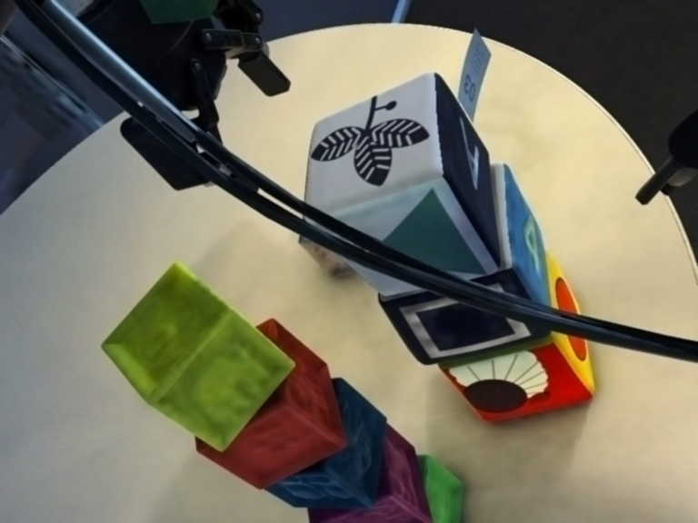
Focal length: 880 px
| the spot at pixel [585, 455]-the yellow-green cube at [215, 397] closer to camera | the yellow-green cube at [215, 397] |
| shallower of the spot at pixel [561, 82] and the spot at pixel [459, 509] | the spot at pixel [459, 509] |
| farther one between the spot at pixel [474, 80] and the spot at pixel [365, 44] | the spot at pixel [365, 44] |
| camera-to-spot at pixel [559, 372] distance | 544 millimeters |
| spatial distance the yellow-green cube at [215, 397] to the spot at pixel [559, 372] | 239 millimeters |
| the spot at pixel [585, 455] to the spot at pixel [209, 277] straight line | 405 millimeters |
